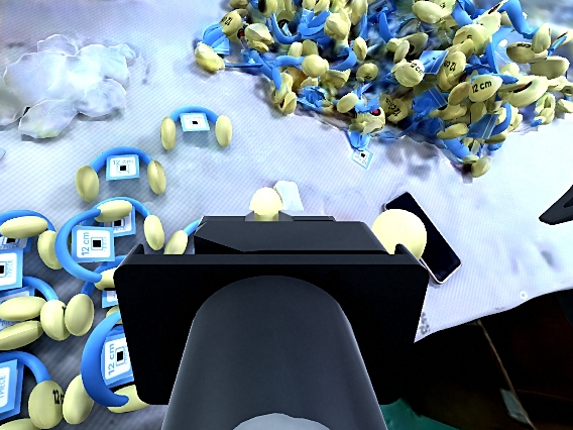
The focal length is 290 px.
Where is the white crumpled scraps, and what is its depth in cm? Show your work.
Position in the image: (64, 71)
Edge pixels: (36, 52), (66, 126)
Apparent size = sqrt((66 - 36)^2 + (126 - 52)^2) = 80 px
Actual size: about 12.2 cm
Depth = focal length * actual size / apparent size = 290 * 12.2 / 80 = 44.2 cm
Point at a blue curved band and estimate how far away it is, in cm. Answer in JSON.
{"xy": [89, 246], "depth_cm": 33.1}
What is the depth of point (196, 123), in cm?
46.5
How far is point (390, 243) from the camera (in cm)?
17.4
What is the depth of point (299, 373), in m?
0.061
